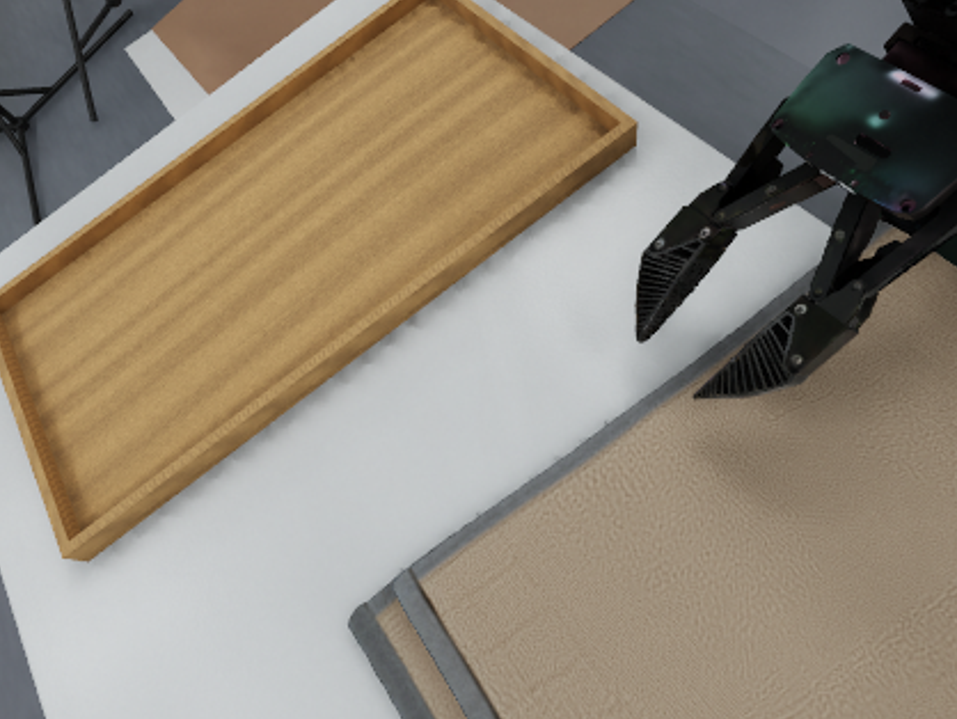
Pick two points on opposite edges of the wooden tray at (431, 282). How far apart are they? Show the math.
Actual size ~ 49.2 cm
Edge pixels: (69, 558), (629, 133)
Size in pixels = sqrt((629 - 69)**2 + (558 - 133)**2) = 703 px
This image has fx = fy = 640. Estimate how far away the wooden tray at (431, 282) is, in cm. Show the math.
Distance = focal length * actual size / size in pixels = 640 * 49.2 / 703 = 44.8 cm
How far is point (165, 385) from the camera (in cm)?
49.3
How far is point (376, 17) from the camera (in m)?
0.572
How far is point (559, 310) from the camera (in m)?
0.440
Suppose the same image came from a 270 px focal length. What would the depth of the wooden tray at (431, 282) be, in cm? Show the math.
Distance = focal length * actual size / size in pixels = 270 * 49.2 / 703 = 18.9 cm
